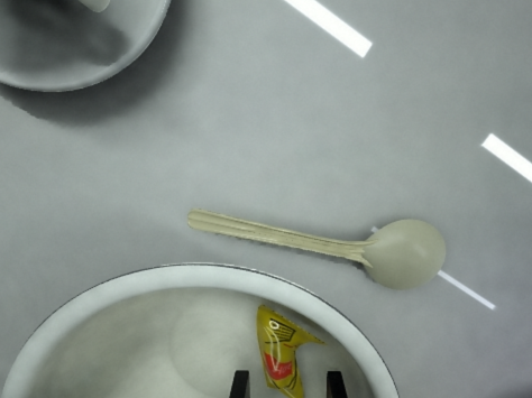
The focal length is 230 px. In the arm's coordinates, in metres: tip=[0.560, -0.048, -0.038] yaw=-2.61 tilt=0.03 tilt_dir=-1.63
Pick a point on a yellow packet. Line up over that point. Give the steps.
Yellow packet: at (273, 332)
Where the gripper would land: (283, 360)
Offset right in the image: about -0.006 m
Offset up in the image: about 0.016 m
Image right, in the arm's axes = (cos(yaw), sin(yaw)) = (cos(-2.61), sin(-2.61)) = (-0.862, -0.507)
Image up, in the arm's axes = (-sin(yaw), cos(yaw)) = (0.507, -0.862)
Move = offset right * image right + offset up * image up = -0.006 * (-0.862, -0.507) + 0.016 * (0.507, -0.862) = (0.013, -0.011) m
Target = tip + move = (0.560, -0.048) + (0.013, -0.011) = (0.573, -0.059) m
Distance to move = sqrt(0.013^2 + (-0.011)^2) = 0.017 m
Lined up to begin with (within 0.02 m)? 0.017 < 0.02, so yes
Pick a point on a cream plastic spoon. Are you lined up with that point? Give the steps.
Cream plastic spoon: at (397, 251)
Where the gripper would land: (283, 360)
Offset right in the image: about 0.060 m
Offset up in the image: about 0.060 m
Image right, in the arm's axes = (cos(yaw), sin(yaw)) = (cos(-2.61), sin(-2.61)) = (-0.862, -0.507)
Image up, in the arm's axes = (-sin(yaw), cos(yaw)) = (0.507, -0.862)
Move = offset right * image right + offset up * image up = 0.060 * (-0.862, -0.507) + 0.060 * (0.507, -0.862) = (-0.021, -0.082) m
Target = tip + move = (0.560, -0.048) + (-0.021, -0.082) = (0.539, -0.130) m
Distance to move = sqrt((-0.021)^2 + (-0.082)^2) = 0.085 m
Lined up (within 0.02 m)? 0.085 >= 0.02, so no
